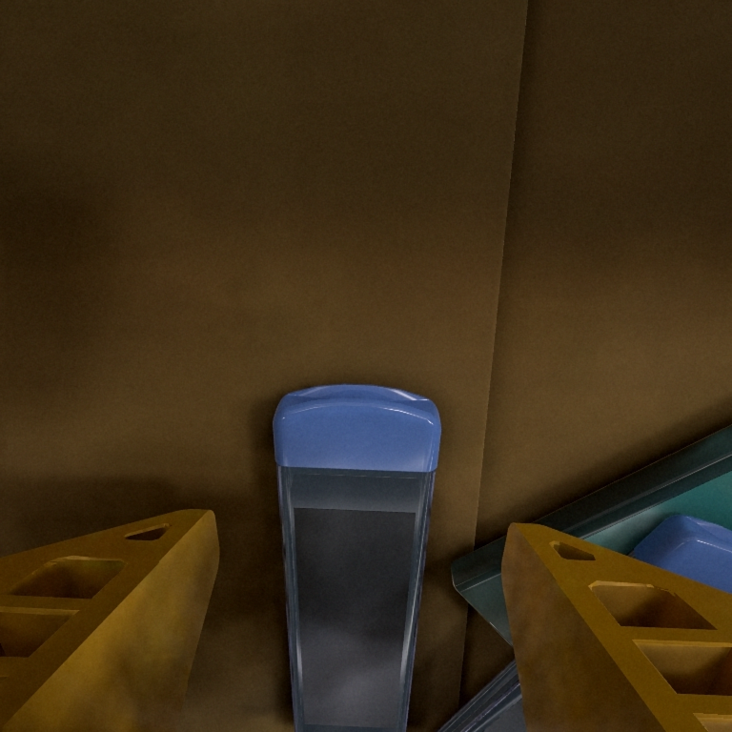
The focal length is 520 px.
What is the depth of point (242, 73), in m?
0.075
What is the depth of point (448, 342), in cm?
9.4
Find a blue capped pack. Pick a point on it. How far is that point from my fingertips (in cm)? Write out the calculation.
Where the fingertips would meet: at (357, 537), depth ≈ 9.6 cm
Blue capped pack: at (334, 619), depth ≈ 11.8 cm
Forward = object depth − fingertip depth = 11.8 − 9.6 = 2.2 cm
Right of the fingertips ≈ -0.6 cm
Down from the fingertips ≈ 2.6 cm
Straight-line distance = √(forward² + right² + down²) = √(2.2² + (-0.6)² + 2.6²) = 3.5 cm
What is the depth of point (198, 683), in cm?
14.5
